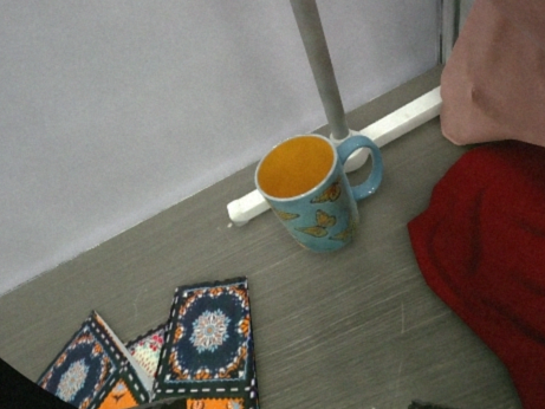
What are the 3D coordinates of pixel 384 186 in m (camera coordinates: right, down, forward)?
(0.141, -0.023, 0.370)

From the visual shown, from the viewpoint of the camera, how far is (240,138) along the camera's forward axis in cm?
50.9

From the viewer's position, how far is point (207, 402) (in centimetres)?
30.2

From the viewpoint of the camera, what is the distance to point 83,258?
549 millimetres

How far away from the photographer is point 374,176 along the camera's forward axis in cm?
33.7

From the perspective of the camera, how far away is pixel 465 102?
0.328 metres

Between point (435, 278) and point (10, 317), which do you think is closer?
point (435, 278)

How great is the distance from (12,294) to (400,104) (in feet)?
2.525

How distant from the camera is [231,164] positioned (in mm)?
543

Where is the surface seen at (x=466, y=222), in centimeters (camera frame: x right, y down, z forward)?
(18.7, 1.8, 28.4)

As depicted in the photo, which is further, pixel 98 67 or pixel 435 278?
pixel 98 67

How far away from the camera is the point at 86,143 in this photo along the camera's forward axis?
45.1 centimetres

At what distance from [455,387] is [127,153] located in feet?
1.649

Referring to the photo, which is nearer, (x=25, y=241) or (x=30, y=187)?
(x=30, y=187)

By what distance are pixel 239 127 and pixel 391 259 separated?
1.033ft

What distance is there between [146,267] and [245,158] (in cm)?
24.5

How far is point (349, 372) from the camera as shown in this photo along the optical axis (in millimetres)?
272

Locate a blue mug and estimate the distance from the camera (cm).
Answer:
(283,180), 34.8 cm
